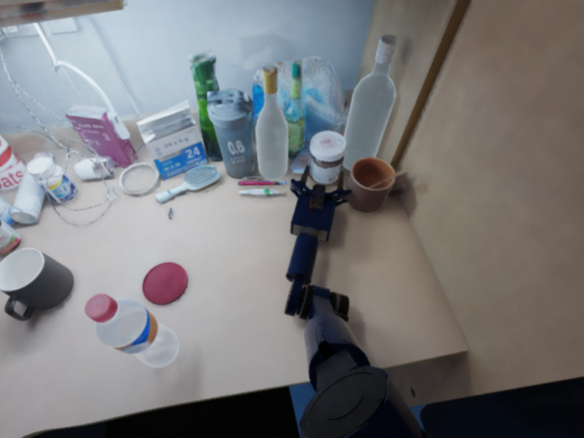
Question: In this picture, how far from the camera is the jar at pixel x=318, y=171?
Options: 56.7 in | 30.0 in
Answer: 30.0 in

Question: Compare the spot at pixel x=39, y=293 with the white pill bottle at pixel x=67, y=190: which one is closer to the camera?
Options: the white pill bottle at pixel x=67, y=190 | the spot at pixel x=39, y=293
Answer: the spot at pixel x=39, y=293

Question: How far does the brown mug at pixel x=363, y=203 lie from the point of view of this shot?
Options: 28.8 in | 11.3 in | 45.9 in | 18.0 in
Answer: 28.8 in

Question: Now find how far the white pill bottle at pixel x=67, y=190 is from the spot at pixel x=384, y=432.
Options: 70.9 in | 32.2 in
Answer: 32.2 in

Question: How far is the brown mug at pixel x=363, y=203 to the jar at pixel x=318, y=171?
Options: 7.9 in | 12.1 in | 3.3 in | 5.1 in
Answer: 5.1 in

